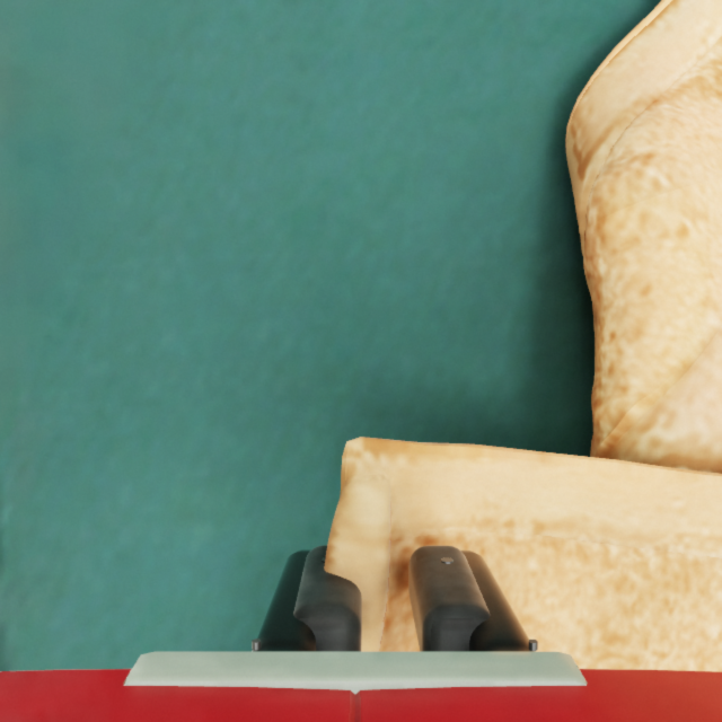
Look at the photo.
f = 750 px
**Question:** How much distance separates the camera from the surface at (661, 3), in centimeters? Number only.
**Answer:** 18.9

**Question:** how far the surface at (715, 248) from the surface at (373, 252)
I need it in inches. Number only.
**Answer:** 3.2

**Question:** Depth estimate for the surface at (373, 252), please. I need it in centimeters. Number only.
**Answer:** 20.0

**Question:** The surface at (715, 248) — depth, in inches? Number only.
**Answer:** 6.5

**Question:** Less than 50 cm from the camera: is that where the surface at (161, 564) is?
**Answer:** Yes.

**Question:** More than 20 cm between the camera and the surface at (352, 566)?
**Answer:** No.

